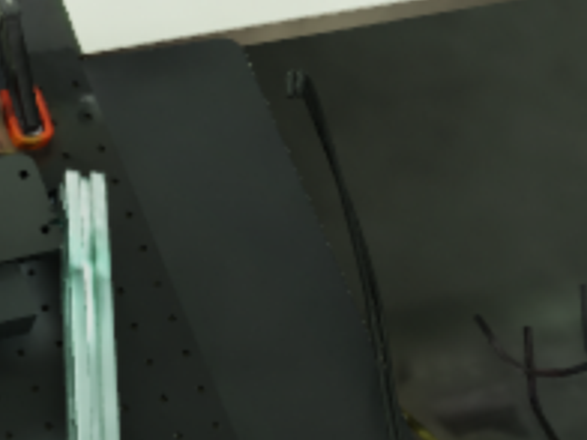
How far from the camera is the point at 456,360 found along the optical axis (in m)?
2.466

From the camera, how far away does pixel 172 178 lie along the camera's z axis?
1.454 metres

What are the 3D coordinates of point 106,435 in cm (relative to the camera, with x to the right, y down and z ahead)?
(-10.8, 12.4, 128.4)

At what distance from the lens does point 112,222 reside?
1407 mm

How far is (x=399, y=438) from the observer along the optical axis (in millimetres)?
1394

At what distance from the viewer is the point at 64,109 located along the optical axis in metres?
1.440

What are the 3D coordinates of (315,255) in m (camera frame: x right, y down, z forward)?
(0.014, 0.023, 1.458)

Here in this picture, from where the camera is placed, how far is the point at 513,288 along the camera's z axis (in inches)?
99.96

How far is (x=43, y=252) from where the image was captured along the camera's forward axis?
4.403ft

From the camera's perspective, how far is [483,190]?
2.596m

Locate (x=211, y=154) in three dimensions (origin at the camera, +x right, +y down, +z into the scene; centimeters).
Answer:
(-5.4, -4.3, 147.4)

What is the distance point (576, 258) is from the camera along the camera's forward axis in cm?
258.8
